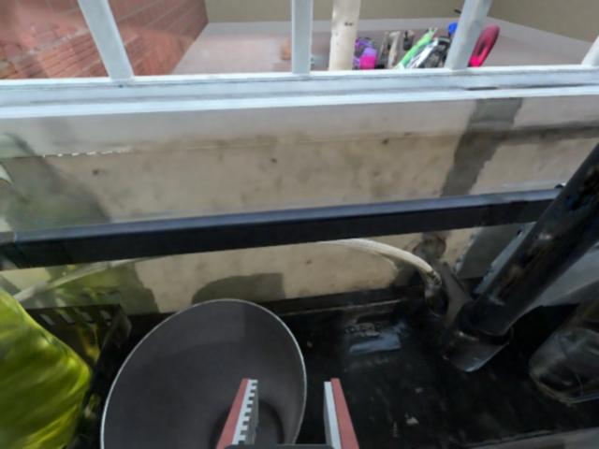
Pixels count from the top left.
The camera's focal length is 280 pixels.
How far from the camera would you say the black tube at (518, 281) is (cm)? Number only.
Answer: 15.7
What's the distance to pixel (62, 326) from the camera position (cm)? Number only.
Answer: 20.9
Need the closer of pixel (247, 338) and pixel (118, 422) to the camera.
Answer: pixel (118, 422)
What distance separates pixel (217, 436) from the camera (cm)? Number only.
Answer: 23.8
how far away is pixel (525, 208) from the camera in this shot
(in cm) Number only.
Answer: 17.8
